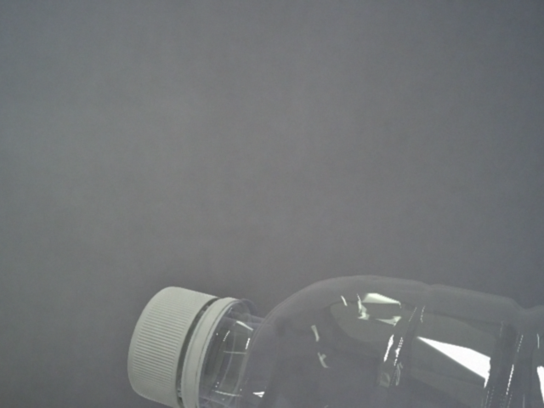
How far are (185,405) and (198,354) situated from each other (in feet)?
0.050

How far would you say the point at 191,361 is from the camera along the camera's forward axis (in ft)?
0.575

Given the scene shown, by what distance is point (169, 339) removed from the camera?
0.179 metres

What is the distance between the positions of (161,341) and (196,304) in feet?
0.042

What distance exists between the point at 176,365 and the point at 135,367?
12 mm

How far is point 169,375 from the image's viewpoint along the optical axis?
17.8 cm

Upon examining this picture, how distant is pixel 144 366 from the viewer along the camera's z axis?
0.594ft

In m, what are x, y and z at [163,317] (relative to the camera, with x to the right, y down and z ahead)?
(-0.027, 0.029, 0.183)

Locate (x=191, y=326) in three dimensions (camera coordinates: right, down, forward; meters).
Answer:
(-0.020, 0.031, 0.181)

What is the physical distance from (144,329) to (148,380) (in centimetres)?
1.3

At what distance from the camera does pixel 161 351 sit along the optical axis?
17.9 centimetres

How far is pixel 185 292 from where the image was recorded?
19.1 centimetres

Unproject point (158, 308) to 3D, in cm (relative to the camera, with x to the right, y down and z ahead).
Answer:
(-2.9, 2.7, 18.5)

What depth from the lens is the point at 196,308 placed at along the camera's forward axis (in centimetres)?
18.4

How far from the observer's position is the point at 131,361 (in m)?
0.182

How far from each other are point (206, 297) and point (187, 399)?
0.087 feet

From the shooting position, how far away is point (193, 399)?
17.7cm
